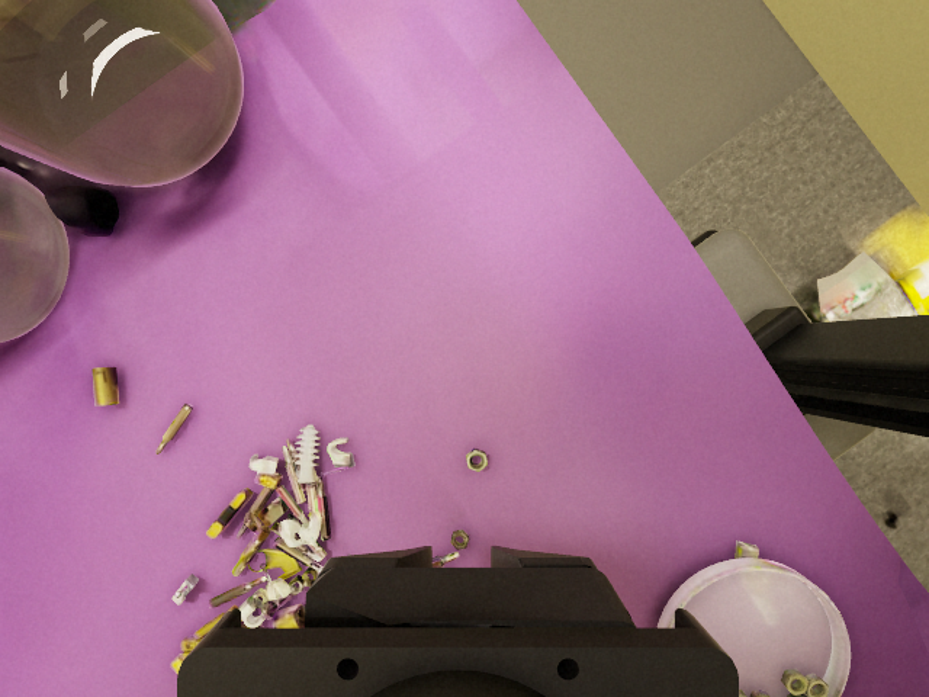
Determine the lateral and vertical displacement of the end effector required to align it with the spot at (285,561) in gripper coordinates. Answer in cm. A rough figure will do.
9 centimetres to the left / 2 centimetres down
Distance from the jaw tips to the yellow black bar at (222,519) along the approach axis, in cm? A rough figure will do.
4 centimetres
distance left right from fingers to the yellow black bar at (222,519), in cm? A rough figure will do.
12 centimetres to the left
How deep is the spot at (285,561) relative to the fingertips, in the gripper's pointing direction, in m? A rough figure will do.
0.05 metres
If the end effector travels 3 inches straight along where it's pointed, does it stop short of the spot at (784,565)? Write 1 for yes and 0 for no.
0
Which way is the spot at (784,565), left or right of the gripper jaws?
Right
